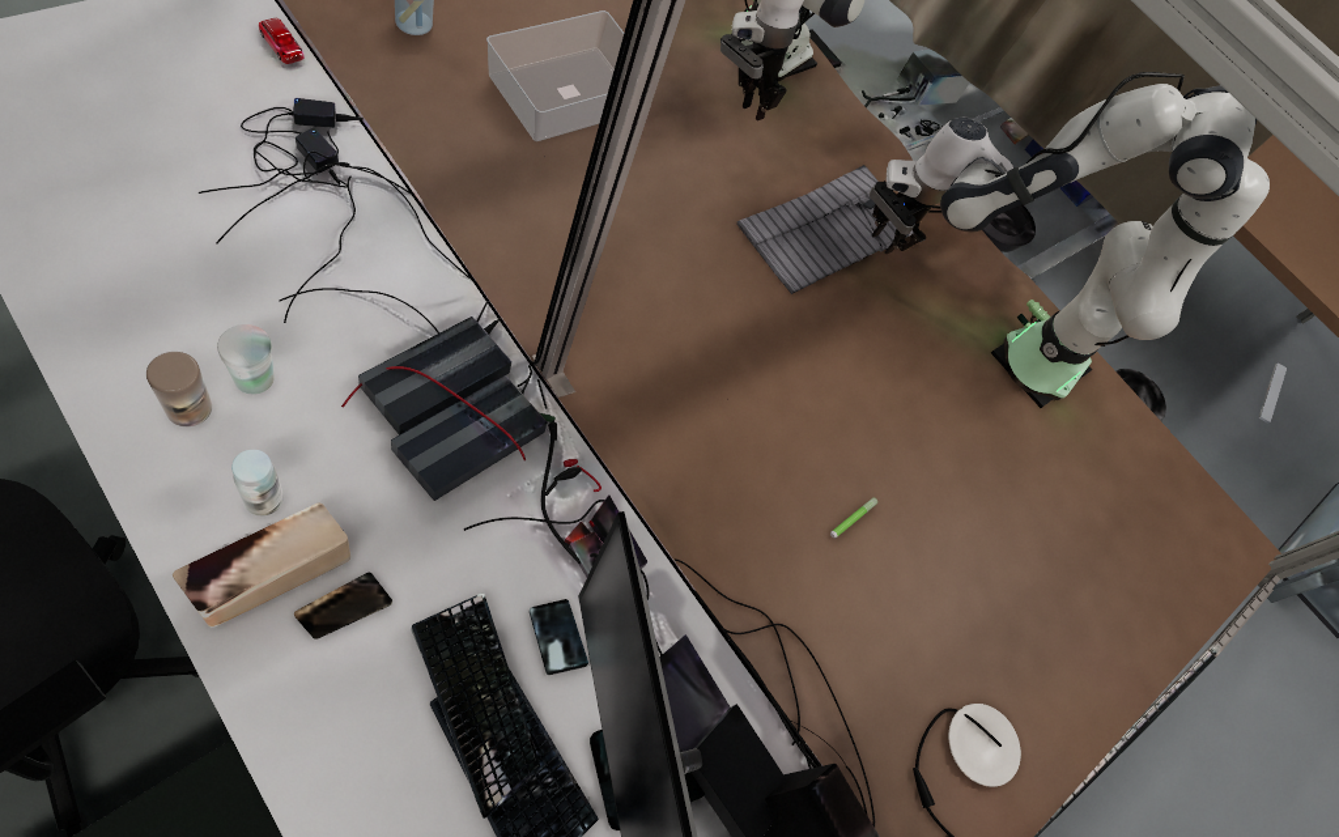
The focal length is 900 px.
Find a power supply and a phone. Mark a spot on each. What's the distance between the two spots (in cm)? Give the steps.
Power supply: at (450, 434), depth ≈ 158.3 cm
Phone: at (561, 628), depth ≈ 150.3 cm
Difference across the image ≈ 38.3 cm
Depth difference = 158.3 - 150.3 = 8.0 cm
Distance = √(difference across the image² + depth difference²) = √(38.3² + 8.0²) = 39.1 cm
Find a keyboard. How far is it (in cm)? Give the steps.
Location: (479, 700)
Opposite edges: (447, 609), (515, 791)
Apparent size = √((515 - 447)² + (791 - 609)²) = 194 px
Real size ≈ 29.7 cm
Depth = focal length · real size / apparent size = 900 · 29.7 / 194 = 137.8 cm
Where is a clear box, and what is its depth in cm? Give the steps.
Location: (561, 63)
Opposite edges: (549, 22), (573, 132)
Apparent size = √((573 - 549)² + (132 - 22)²) = 113 px
Real size ≈ 26.4 cm
Depth = focal length · real size / apparent size = 900 · 26.4 / 113 = 210.3 cm
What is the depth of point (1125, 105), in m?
1.490
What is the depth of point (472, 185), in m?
1.900
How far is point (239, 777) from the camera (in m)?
1.300
